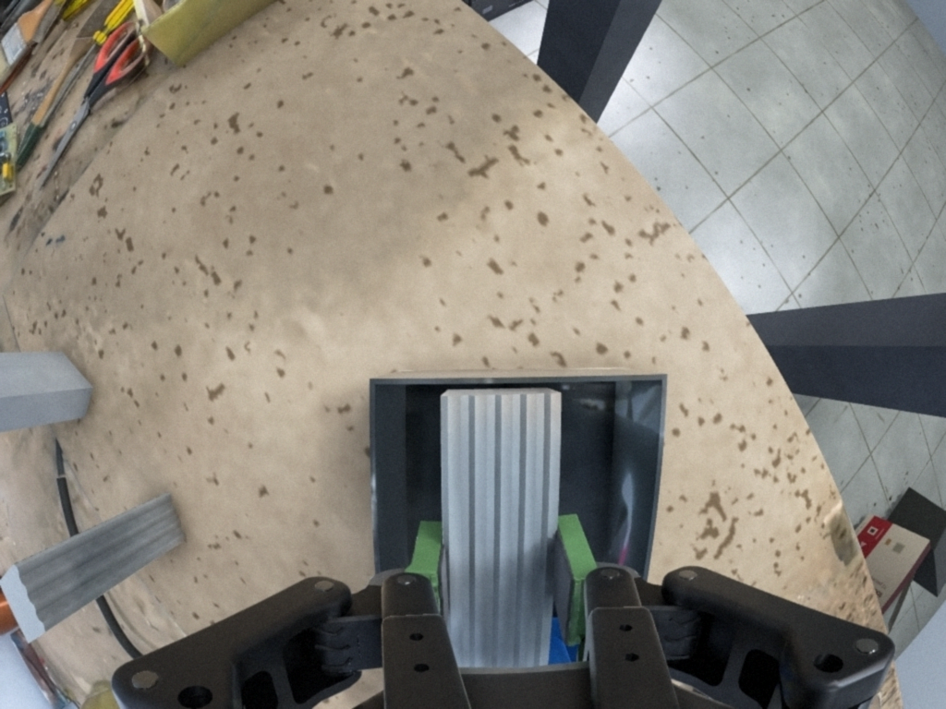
According to the camera on the gripper, do we move up or down to point at the yellow screwdriver located at [118, 18]? Answer in a sentence. -> Pointing the TCP at the yellow screwdriver located at [118, 18] means moving it in the image up.
How much farther forward along the gripper's pointing direction is the yellow screwdriver located at [118, 18] than the fingertips? Answer in a sentence. -> Along where the gripper points, the separation between its tips and the yellow screwdriver located at [118, 18] is 1.6 inches.
left or right of the gripper, the yellow screwdriver located at [118, 18]? Answer in a sentence. -> For alignment with the yellow screwdriver located at [118, 18], the direction of travel is left.
